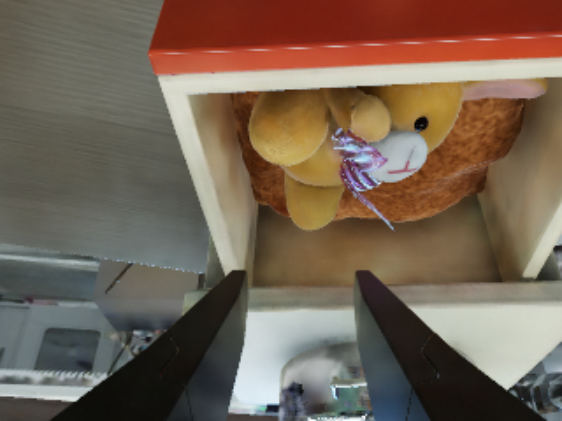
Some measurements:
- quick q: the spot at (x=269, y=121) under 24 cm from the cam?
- yes
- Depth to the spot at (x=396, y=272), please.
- 21.3 cm
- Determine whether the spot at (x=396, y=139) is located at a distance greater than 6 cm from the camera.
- yes
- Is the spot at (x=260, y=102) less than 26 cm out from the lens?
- yes
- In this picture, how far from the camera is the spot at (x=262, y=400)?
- 30.6 cm
